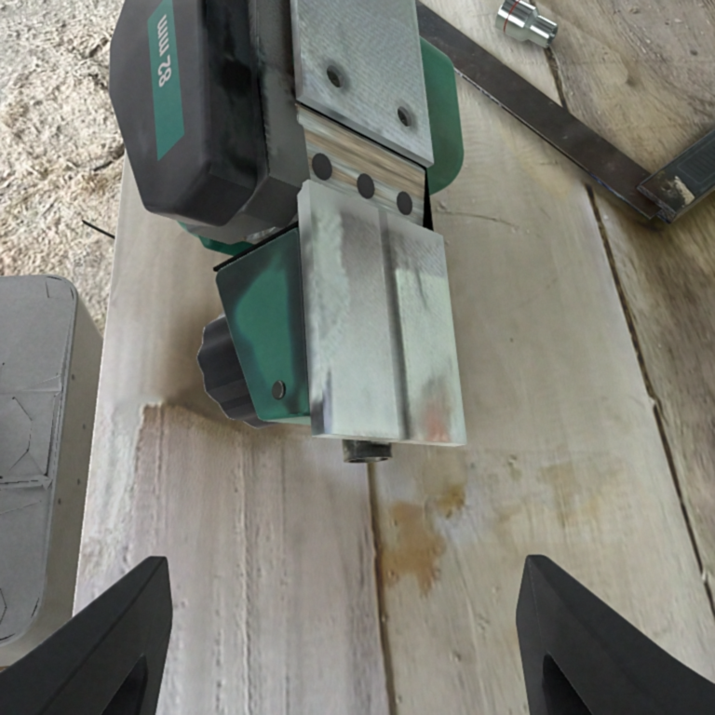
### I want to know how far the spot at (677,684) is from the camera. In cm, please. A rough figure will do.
around 7cm

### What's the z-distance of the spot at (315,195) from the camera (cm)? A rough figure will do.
around 23cm

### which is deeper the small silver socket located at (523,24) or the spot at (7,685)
the small silver socket located at (523,24)

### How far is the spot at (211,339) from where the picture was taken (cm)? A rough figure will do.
around 28cm

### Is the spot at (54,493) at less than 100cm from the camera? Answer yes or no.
yes

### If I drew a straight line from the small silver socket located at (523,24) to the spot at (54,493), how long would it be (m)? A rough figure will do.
around 0.73m

